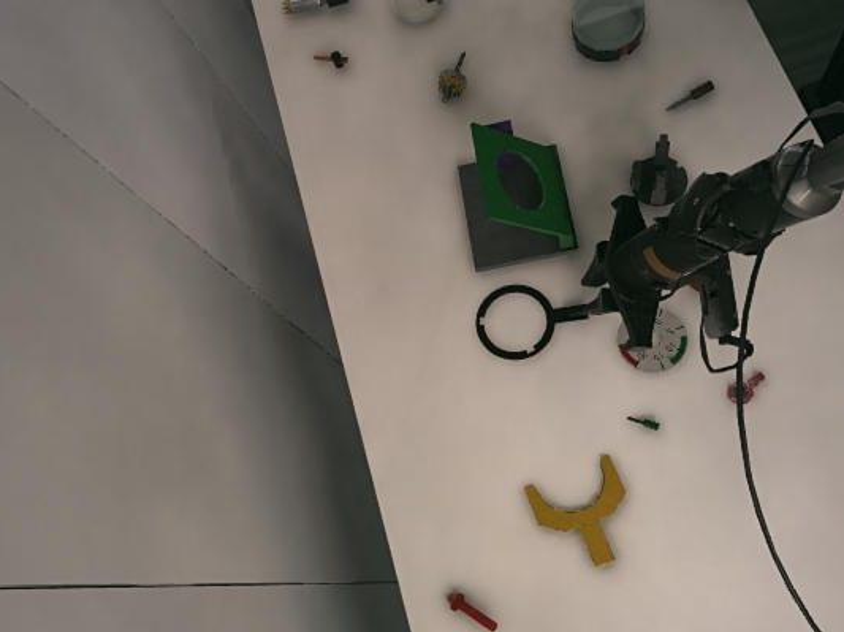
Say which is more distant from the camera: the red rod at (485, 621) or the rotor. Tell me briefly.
The more distant is the rotor.
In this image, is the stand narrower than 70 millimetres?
no
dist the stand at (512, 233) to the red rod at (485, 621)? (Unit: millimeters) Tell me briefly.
~442 millimetres
